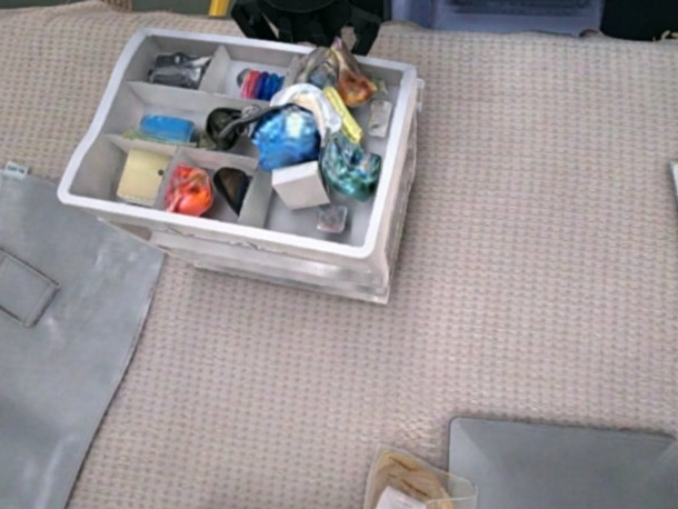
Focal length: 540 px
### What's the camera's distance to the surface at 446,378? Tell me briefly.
539 mm, roughly.

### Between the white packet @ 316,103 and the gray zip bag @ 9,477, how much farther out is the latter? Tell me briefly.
219 mm behind.

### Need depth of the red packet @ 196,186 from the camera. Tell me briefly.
About 361 mm from the camera.

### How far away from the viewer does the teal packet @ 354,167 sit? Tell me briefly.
352 mm or so.

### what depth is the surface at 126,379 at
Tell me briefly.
About 578 mm.

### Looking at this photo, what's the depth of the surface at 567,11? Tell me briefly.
About 766 mm.

